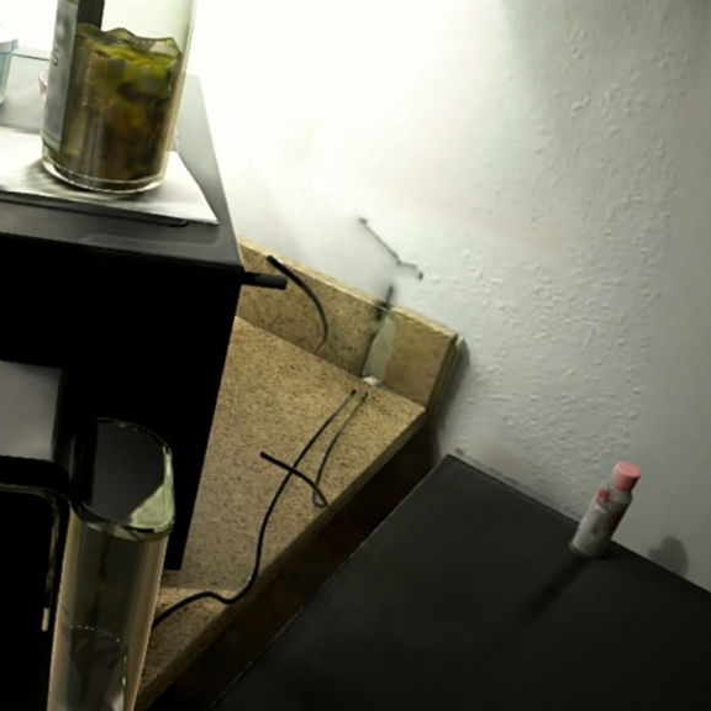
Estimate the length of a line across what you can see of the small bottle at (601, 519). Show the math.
Physical size ≈ 10.6 cm
Opposite edges: (584, 554), (631, 464)
Size in the image = √((631 - 584)² + (554 - 464)²) = 102 px
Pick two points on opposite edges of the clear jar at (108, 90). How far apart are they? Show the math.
Physical size ≈ 9.3 cm
Opposite edges: (47, 83), (181, 99)
Size in the image = √((181 - 47)² + (99 - 83)²) = 135 px
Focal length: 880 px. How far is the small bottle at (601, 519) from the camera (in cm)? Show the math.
Distance = focal length · physical size / size in the image = 880 · 10.6 / 102 = 91.5 cm
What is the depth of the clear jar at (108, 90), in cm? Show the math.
Distance = focal length · physical size / size in the image = 880 · 9.3 / 135 = 60.6 cm
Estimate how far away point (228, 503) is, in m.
0.823
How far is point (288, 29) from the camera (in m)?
0.979
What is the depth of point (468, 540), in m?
0.877
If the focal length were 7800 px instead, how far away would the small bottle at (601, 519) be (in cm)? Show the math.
Distance = focal length · physical size / size in the image = 7800 · 10.6 / 102 = 810.6 cm
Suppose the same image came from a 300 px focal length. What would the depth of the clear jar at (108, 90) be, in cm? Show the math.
Distance = focal length · physical size / size in the image = 300 · 9.3 / 135 = 20.7 cm
